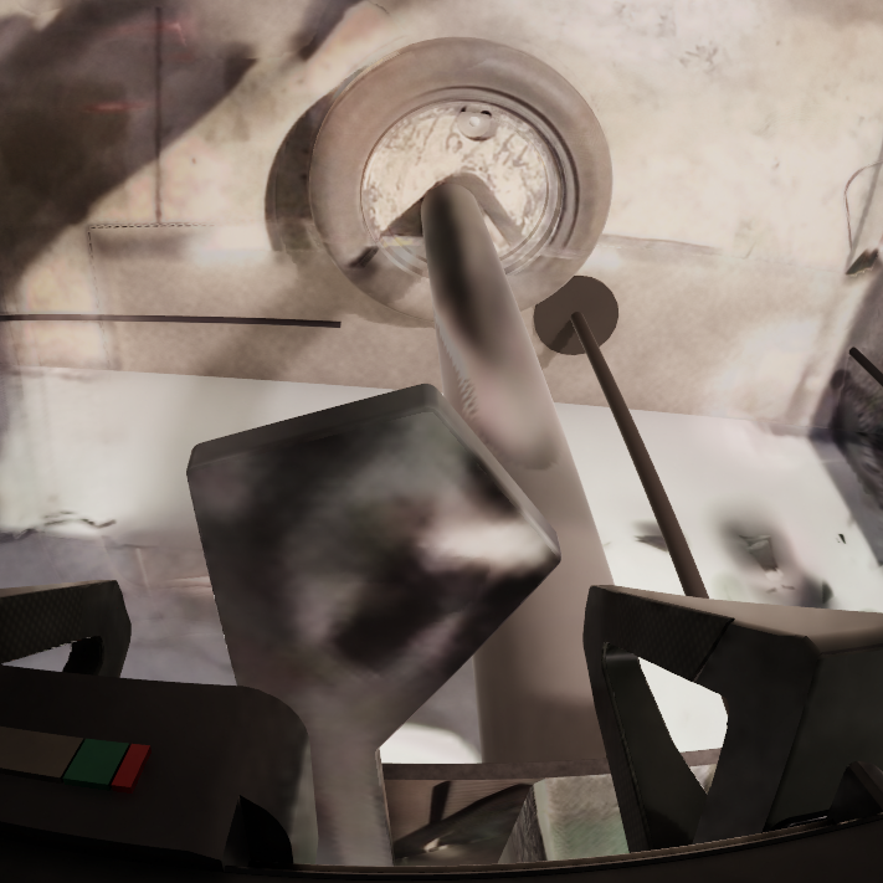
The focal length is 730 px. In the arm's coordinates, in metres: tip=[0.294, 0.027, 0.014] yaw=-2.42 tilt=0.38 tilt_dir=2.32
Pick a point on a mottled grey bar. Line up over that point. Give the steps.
Mottled grey bar: pixel (414, 568)
Going straight down, the gripper lands at: (355, 540)
Error right in the image ≈ 0.013 m
Error up in the image ≈ -0.009 m
Image right, in the arm's axes = (cos(yaw), sin(yaw)) = (cos(-2.42), sin(-2.42)) = (-0.751, -0.661)
Image up, in the arm's axes = (-sin(yaw), cos(yaw)) = (0.661, -0.751)
Move = error right × image right + error up × image up = 0.013 × (-0.751, -0.661) + (-0.009) × (0.661, -0.751) = (-0.016, -0.002) m
New position = tip + move = (0.294, 0.027) + (-0.016, -0.002) = (0.278, 0.025) m
Distance to move = √((-0.016)² + (-0.002)²) = 0.016 m
Lined up before moving (within 0.02 m)? 0.016 < 0.02, so yes
